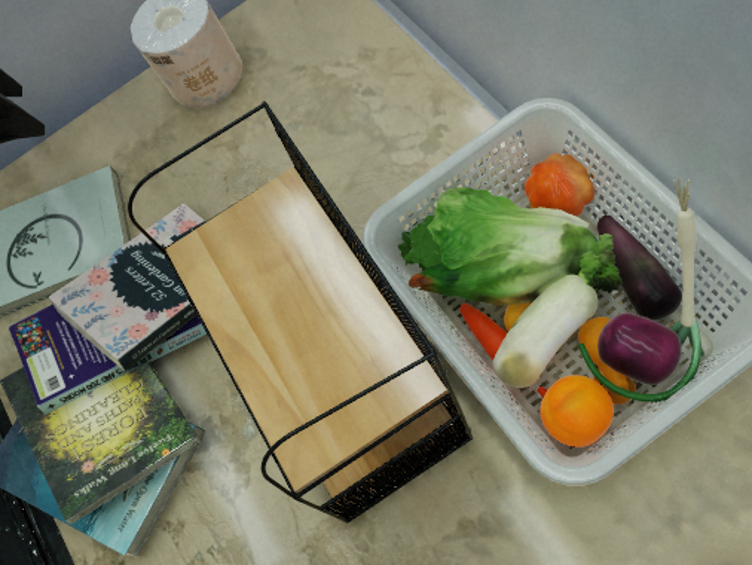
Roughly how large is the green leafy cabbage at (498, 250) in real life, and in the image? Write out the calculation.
Real size ≈ 17.7 cm
Endpoints: (411, 230), (580, 270)
Size in the image = sqrt((580 - 411)^2 + (270 - 230)^2) = 174 px
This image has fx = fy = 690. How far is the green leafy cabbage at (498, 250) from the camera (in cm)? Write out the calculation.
Depth = focal length * real size / size in the image = 690 * 17.7 / 174 = 70.2 cm
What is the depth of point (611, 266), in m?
0.669
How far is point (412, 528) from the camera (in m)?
0.703
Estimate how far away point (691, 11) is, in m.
0.499
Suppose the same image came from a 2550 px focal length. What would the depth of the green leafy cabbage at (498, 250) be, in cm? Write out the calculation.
Depth = focal length * real size / size in the image = 2550 * 17.7 / 174 = 259.4 cm
